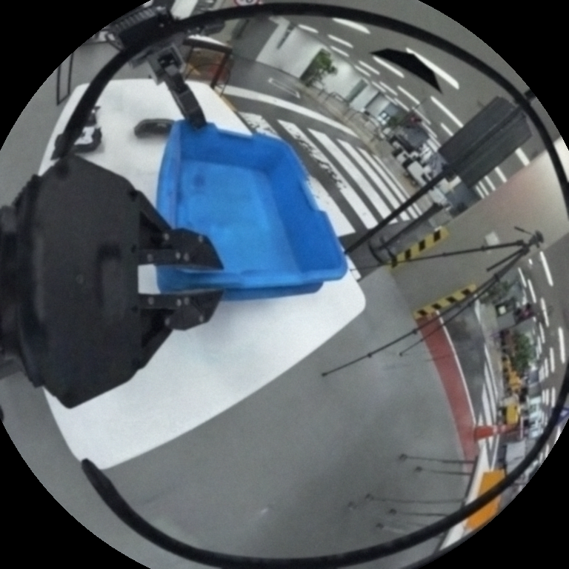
estimated depth of the black packet at pixel column 150, row 127 (millimetres) = 342
farther of the point at column 361, row 450 and the point at column 138, row 110 = point at column 361, row 450
spatial distance the black packet at pixel column 150, row 127 to the point at column 193, row 387 (millimetres) = 546
which farther the point at column 184, row 251 vs the point at column 84, row 214 = point at column 184, row 251
range the point at column 172, row 352 to the point at column 361, row 450 (millimetres) = 1511
farther of the point at column 315, row 263 and the point at column 193, row 387 = point at column 315, row 263
the point at column 172, row 352 depth (millimetres) = 245
